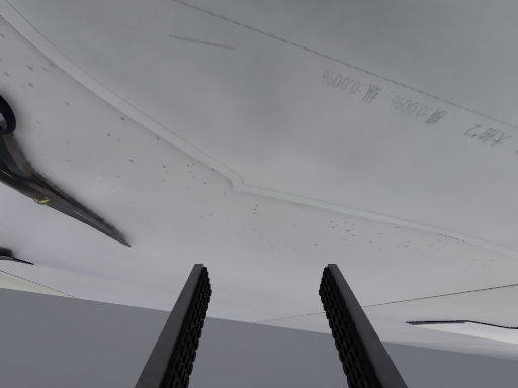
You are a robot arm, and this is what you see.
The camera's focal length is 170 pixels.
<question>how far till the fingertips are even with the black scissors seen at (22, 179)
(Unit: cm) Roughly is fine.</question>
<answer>roughly 10 centimeters</answer>
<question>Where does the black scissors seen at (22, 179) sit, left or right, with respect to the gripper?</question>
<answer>left</answer>
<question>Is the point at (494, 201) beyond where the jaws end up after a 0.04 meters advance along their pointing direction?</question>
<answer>yes</answer>
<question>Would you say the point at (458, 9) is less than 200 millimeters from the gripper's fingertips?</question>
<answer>yes</answer>
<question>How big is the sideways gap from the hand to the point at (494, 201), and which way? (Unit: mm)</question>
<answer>205 millimeters to the right</answer>
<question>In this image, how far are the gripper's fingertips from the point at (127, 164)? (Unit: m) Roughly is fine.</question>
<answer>roughly 0.16 meters</answer>
